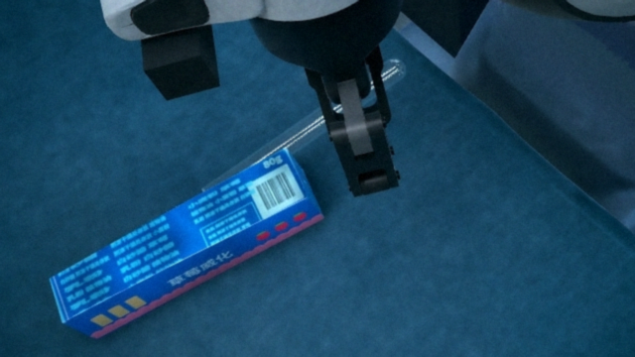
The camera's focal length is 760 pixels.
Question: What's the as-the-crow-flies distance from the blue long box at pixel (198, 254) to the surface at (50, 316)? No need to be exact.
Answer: 16 centimeters

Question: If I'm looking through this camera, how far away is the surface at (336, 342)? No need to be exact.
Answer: 57 centimeters

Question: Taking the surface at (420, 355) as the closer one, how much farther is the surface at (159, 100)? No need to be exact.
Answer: 13 centimeters

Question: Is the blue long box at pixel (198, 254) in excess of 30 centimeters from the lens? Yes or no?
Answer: yes

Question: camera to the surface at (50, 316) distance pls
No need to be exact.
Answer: 63 centimeters

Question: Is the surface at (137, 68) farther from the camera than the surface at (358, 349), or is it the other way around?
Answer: the surface at (137, 68)

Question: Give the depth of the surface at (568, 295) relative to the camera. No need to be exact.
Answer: 55 centimeters

